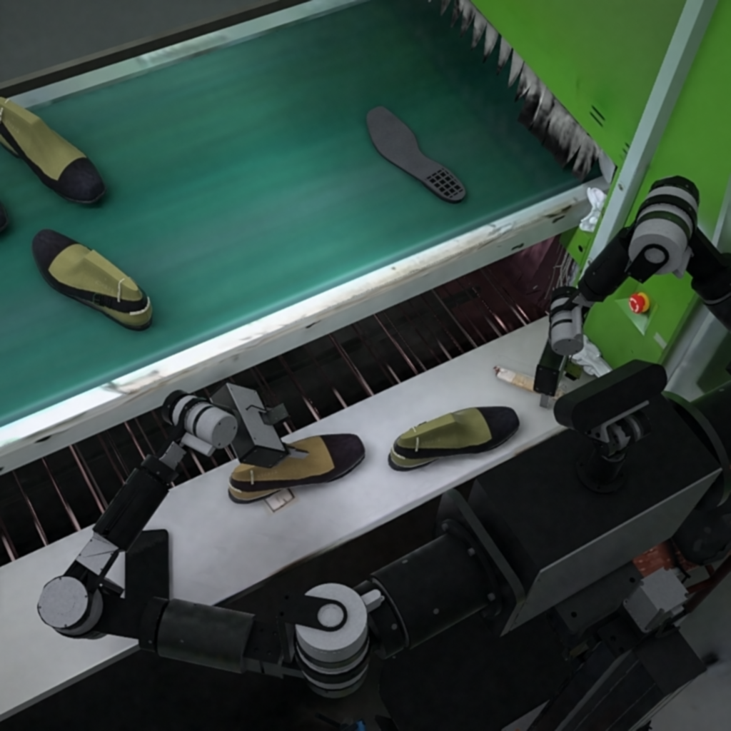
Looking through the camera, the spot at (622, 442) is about 1.42 metres away.
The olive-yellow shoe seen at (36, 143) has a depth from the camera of 1.93 metres.
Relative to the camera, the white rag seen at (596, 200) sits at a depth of 2.03 metres.
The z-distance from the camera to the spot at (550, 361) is 2.00 metres.
